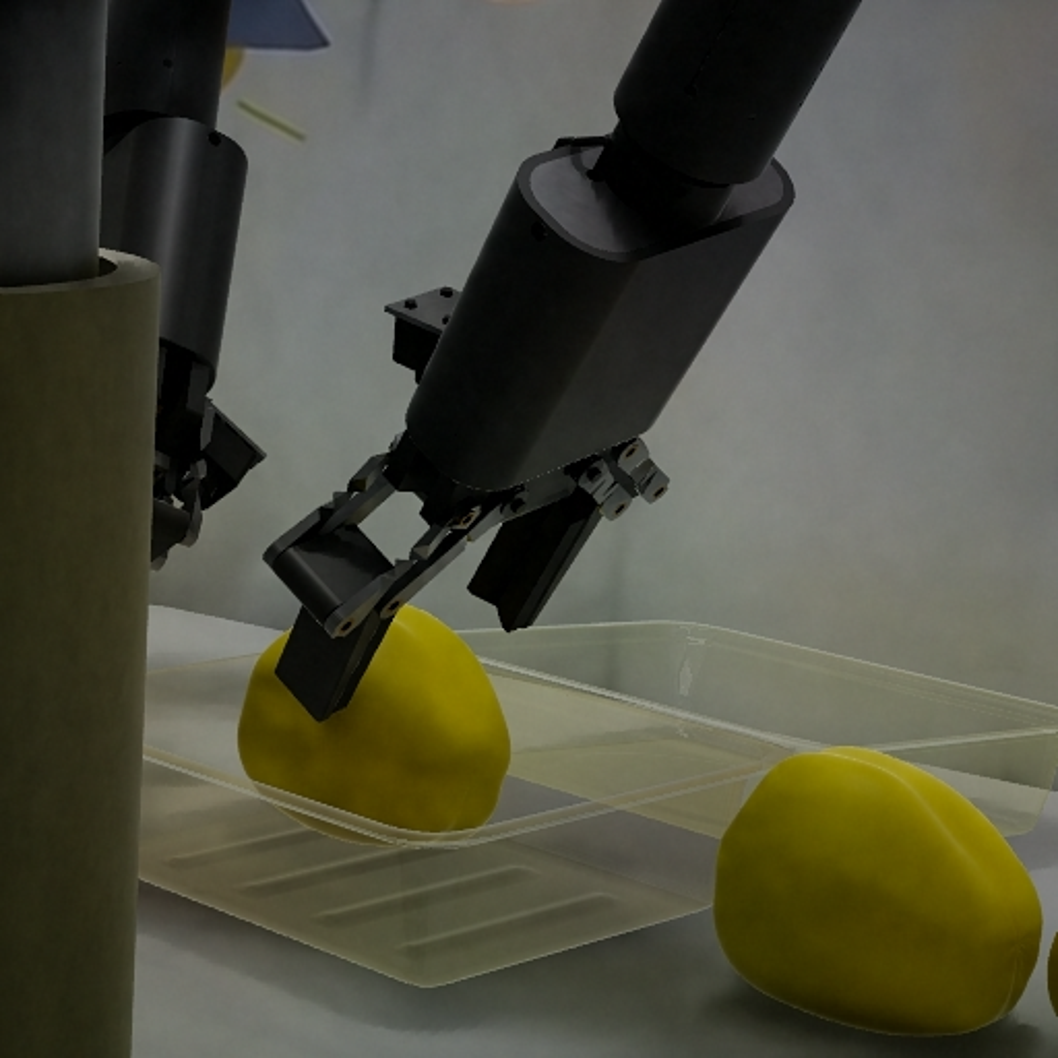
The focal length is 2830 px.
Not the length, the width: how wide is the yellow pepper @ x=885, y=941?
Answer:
roughly 9.1 centimeters
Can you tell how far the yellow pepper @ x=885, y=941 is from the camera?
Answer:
roughly 75.2 centimeters
